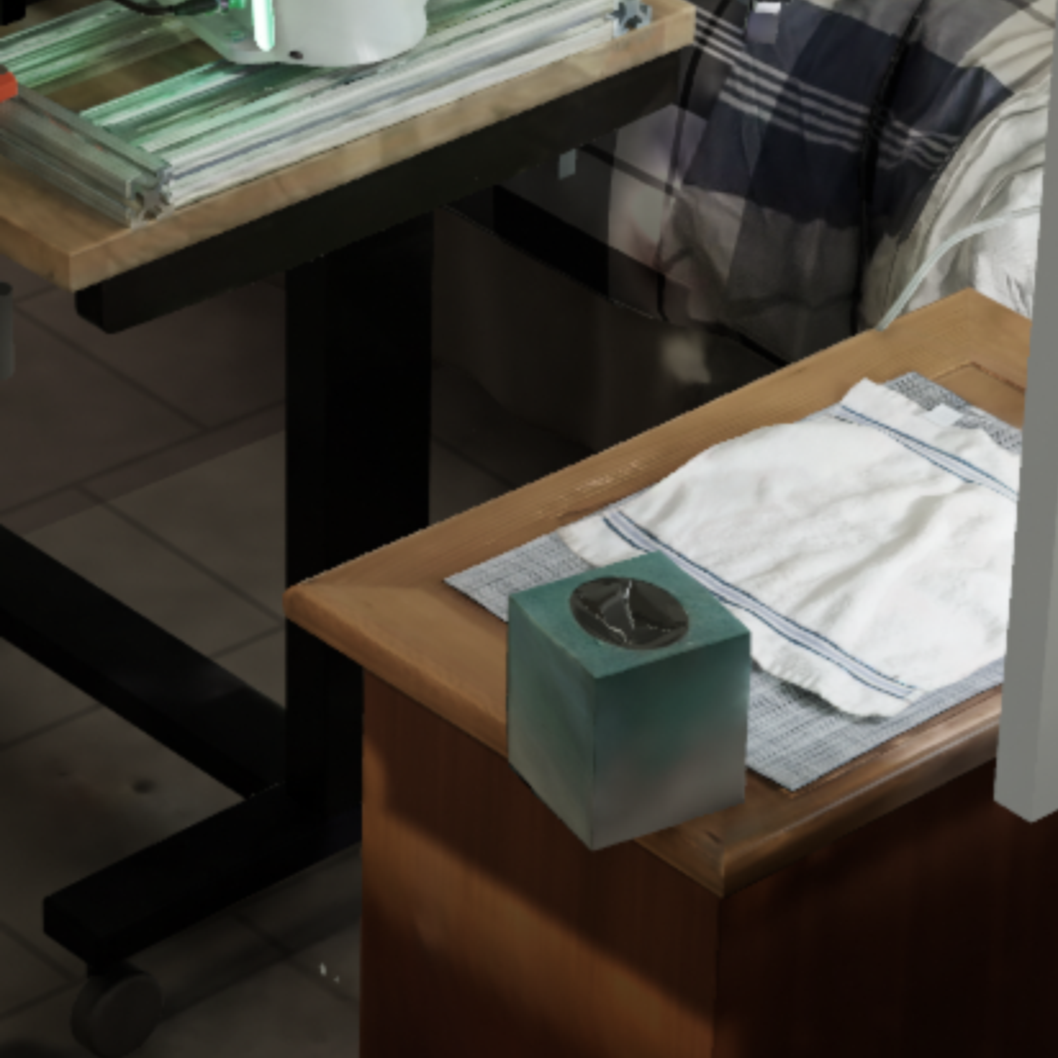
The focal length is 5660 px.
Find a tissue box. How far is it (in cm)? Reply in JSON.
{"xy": [638, 630], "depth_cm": 347.9}
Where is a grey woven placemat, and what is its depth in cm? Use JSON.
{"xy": [789, 733], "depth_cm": 360.6}
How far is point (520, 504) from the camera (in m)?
3.838
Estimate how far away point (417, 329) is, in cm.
423.2
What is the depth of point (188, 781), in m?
4.636
